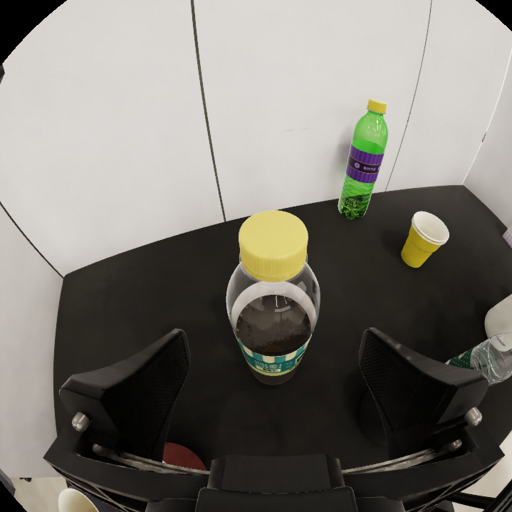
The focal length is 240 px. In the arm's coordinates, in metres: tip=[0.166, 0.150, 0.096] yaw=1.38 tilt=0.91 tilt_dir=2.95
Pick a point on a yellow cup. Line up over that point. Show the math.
Yellow cup: at (418, 246)
Where the gripper would land: (274, 389)
Error right in the image ≈ 0.246 m
Error up in the image ≈ 0.197 m
Image right, in the arm's axes = (cos(yaw), sin(yaw)) = (cos(1.38), sin(1.38)) = (0.190, 0.982)
Image up, in the arm's axes = (-sin(yaw), cos(yaw)) = (-0.982, 0.190)
Move = error right × image right + error up × image up = 0.246 × (0.190, 0.982) + 0.197 × (-0.982, 0.190) = (-0.147, 0.279) m
New position = tip + move = (0.166, 0.150) + (-0.147, 0.279) = (0.019, 0.429) m
Length of the move = √((-0.147)² + 0.279²) = 0.315 m
Lined up already (within 0.02 m)? 0.315 ≥ 0.02, so no
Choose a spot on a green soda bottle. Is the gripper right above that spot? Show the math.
Green soda bottle: at (360, 166)
Where the gripper would land: (274, 389)
Error right in the image ≈ 0.150 m
Error up in the image ≈ 0.315 m
Image right, in the arm's axes = (cos(yaw), sin(yaw)) = (cos(1.38), sin(1.38)) = (0.190, 0.982)
Image up, in the arm's axes = (-sin(yaw), cos(yaw)) = (-0.982, 0.190)
Move = error right × image right + error up × image up = 0.150 × (0.190, 0.982) + 0.315 × (-0.982, 0.190) = (-0.281, 0.207) m
New position = tip + move = (0.166, 0.150) + (-0.281, 0.207) = (-0.115, 0.357) m
Length of the move = √((-0.281)² + 0.207²) = 0.349 m
Lined up (within 0.02 m)? 0.349 ≥ 0.02, so no
